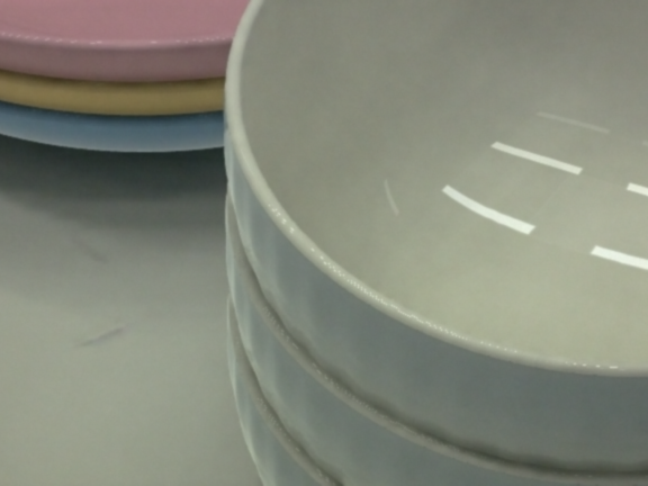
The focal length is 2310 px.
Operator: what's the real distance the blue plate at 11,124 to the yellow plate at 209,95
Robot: 4.4 centimetres.
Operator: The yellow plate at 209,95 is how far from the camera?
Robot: 47.4 centimetres.
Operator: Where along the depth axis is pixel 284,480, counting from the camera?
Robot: 38.2 centimetres.
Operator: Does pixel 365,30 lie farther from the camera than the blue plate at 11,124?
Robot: No.
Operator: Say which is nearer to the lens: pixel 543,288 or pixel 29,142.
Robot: Pixel 543,288.
